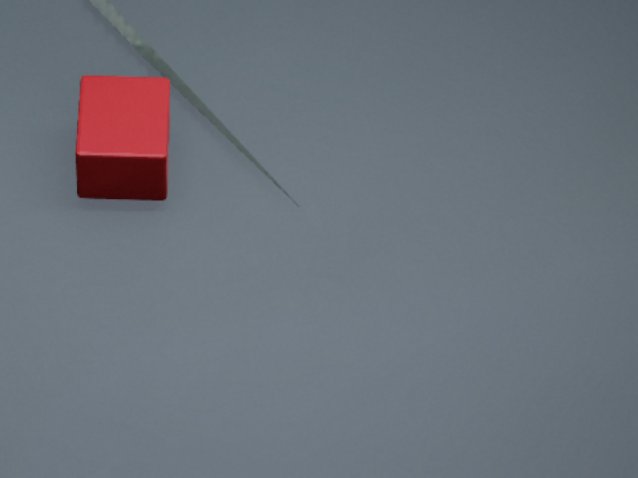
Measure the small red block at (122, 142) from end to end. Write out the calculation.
Physical size ≈ 3.2 cm
Opposite edges: (121, 199), (124, 77)
Size in pixels = √((124 − 121)² + (199 − 77)²) = 122 px
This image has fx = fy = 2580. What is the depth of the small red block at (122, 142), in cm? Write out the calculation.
Depth = focal length × physical size ÷ size in pixels = 2580 × 3.2 ÷ 122 = 67.7 cm
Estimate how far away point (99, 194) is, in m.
0.69
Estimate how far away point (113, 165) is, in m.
0.68
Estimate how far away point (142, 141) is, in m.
0.67
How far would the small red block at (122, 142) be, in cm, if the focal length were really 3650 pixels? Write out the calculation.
Depth = focal length × physical size ÷ size in pixels = 3650 × 3.2 ÷ 122 = 95.7 cm
